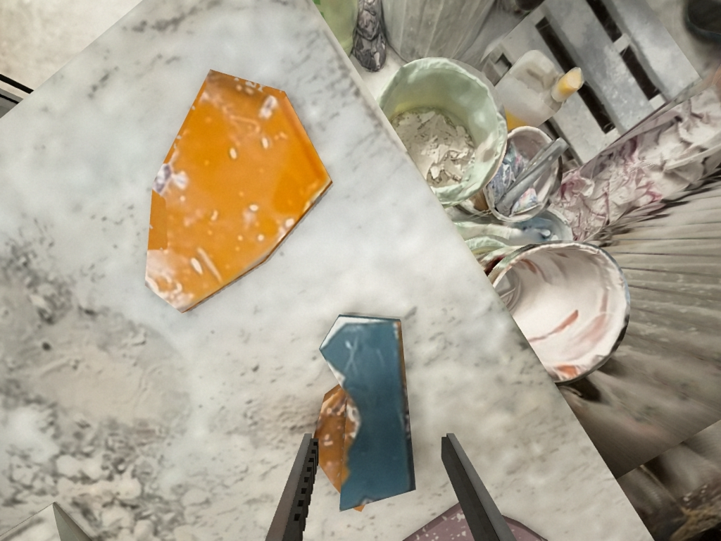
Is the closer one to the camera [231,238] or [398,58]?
[231,238]

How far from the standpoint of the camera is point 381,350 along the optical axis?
12.2 cm

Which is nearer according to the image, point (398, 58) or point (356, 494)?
point (356, 494)

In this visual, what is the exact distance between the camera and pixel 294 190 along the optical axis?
0.122 meters

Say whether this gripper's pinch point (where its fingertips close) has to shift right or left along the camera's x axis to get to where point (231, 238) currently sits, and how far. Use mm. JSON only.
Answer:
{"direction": "left", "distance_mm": 86}

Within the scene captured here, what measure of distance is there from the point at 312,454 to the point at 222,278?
0.343 feet

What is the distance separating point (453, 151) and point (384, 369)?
0.578 metres

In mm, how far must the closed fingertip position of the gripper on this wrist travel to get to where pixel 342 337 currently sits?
55

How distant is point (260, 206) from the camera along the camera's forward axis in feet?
0.402

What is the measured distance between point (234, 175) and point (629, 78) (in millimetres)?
1260

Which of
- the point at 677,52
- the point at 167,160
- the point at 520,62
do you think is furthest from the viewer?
the point at 677,52

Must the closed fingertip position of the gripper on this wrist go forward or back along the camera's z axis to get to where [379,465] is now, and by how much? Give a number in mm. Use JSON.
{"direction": "forward", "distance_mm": 26}

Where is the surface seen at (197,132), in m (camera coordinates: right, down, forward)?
(-0.092, -0.078, 0.119)

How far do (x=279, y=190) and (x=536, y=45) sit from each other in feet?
3.562

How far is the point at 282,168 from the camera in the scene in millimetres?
120

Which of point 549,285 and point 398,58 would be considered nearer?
point 549,285

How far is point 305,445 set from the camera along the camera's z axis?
9.7 cm

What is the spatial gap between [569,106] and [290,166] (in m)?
1.068

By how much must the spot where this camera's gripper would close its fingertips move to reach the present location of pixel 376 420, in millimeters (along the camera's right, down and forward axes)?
(0, 3, 23)

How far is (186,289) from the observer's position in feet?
0.418

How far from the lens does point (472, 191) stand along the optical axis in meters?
0.474

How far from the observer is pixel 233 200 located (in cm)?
12.2

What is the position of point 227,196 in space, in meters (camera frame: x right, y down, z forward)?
(-0.078, -0.043, 0.122)

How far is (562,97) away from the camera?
57.5 cm

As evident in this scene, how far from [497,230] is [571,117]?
0.420 m

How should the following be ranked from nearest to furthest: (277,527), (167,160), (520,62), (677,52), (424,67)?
1. (277,527)
2. (167,160)
3. (424,67)
4. (520,62)
5. (677,52)

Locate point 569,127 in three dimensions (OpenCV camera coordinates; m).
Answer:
(0.711, -0.488, 0.713)
